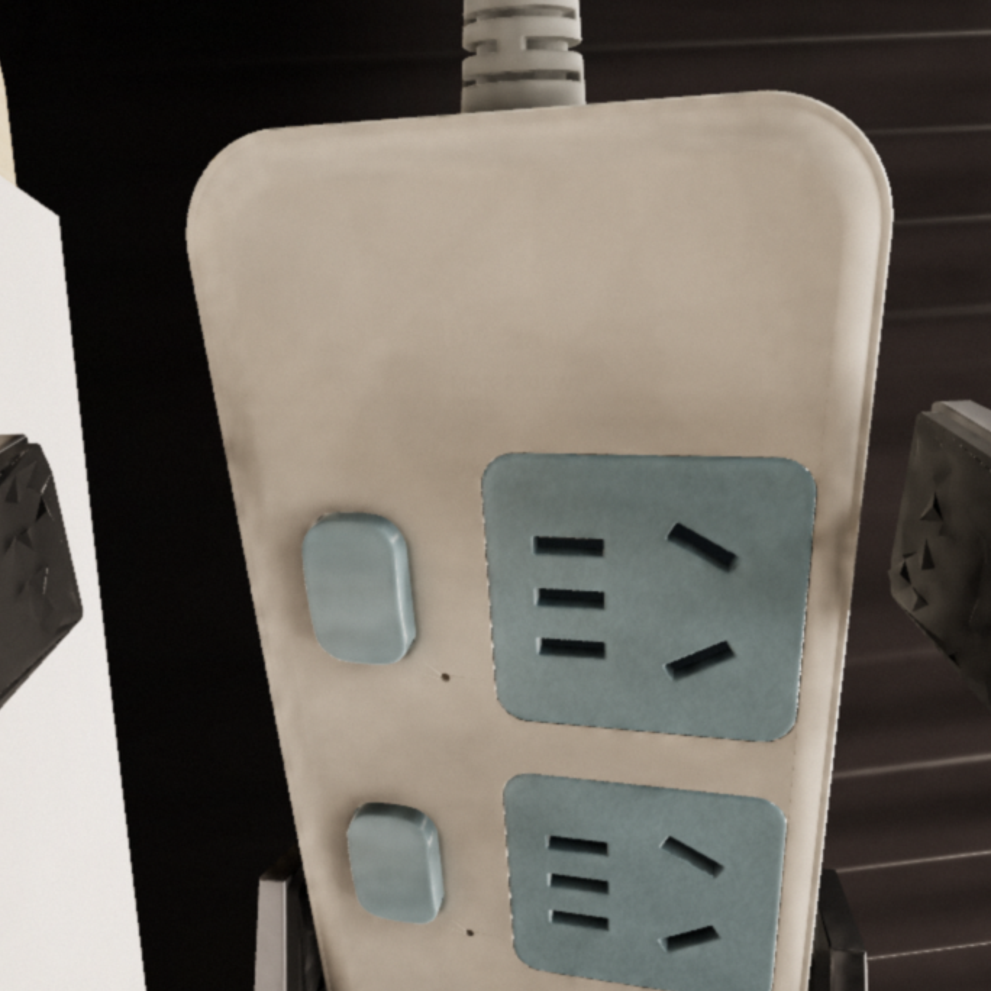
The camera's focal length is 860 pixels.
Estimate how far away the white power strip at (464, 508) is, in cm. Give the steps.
True span: about 6.8 cm
Edges: (236, 508), (860, 508)
Span in the image = 860 - 236 = 624 px
Distance = focal length * true span / span in the image = 860 * 6.8 / 624 = 9.4 cm
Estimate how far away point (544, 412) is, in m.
0.087
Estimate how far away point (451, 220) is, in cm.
8.2
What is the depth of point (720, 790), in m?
0.100
